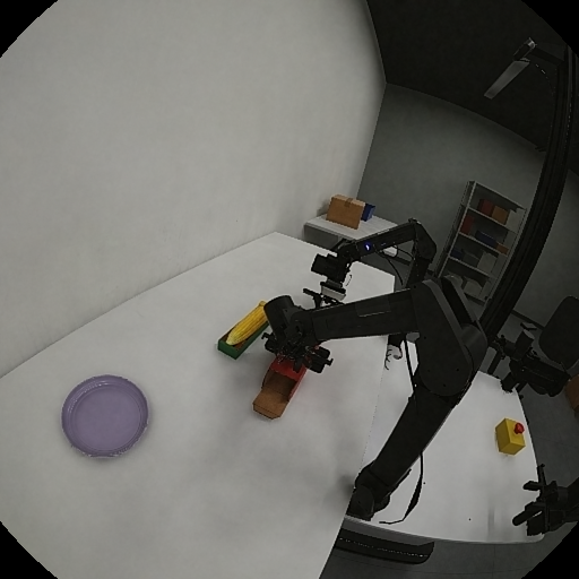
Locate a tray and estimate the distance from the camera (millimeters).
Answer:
(236, 353), 607 millimeters

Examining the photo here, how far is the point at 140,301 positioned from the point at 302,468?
2.172 feet

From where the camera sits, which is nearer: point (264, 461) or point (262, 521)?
point (262, 521)

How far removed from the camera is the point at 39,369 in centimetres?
38.6

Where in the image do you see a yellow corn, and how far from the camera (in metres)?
[257, 318], 0.704 metres

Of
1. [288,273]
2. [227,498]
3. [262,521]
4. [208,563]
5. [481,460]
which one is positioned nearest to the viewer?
[208,563]

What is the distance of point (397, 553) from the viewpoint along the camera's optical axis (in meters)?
0.592

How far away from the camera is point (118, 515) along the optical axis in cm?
22.9

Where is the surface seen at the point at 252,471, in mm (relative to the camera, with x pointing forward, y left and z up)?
(381, 67, -331)

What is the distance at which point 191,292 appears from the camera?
0.827m

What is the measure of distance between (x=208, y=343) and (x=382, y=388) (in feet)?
1.640

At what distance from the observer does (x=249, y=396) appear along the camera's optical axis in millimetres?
532

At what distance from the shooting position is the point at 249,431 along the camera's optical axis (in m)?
0.455

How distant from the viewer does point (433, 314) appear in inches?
8.32

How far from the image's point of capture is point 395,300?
0.263 meters

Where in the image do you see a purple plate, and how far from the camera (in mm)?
[113,400], 413 mm

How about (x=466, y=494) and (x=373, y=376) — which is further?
(x=373, y=376)

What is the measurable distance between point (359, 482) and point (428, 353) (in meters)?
0.272

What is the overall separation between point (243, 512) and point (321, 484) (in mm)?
154

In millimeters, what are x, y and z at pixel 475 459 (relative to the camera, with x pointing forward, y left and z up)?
(449, -501, -458)
